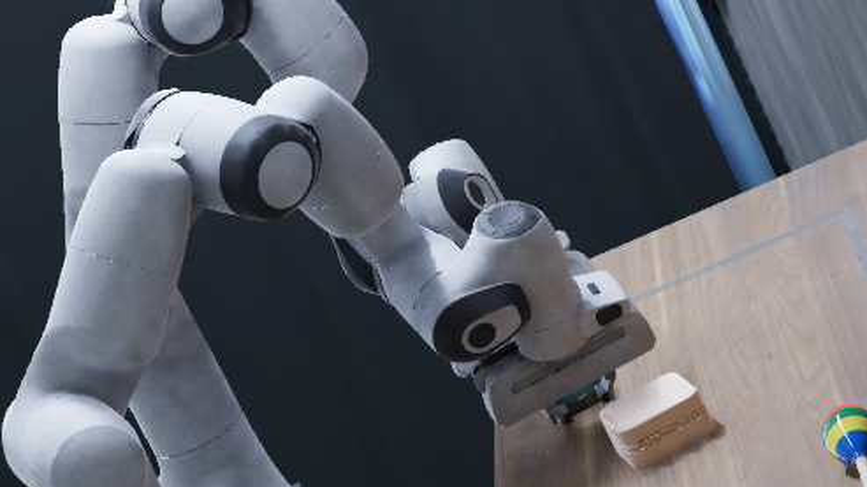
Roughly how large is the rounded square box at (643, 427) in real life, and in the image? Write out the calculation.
Real span ≈ 10.9 cm
Opposite edges: (613, 444), (700, 397)
Span in the image = √((700 − 613)² + (444 − 397)²) = 99 px
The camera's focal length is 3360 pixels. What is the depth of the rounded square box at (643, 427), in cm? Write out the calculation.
Depth = focal length × real span ÷ span in the image = 3360 × 10.9 ÷ 99 = 369.9 cm
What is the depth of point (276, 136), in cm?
323.0
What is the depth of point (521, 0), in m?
5.266
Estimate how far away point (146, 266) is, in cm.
321.4
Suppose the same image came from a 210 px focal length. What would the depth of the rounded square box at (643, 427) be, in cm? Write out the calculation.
Depth = focal length × real span ÷ span in the image = 210 × 10.9 ÷ 99 = 23.1 cm
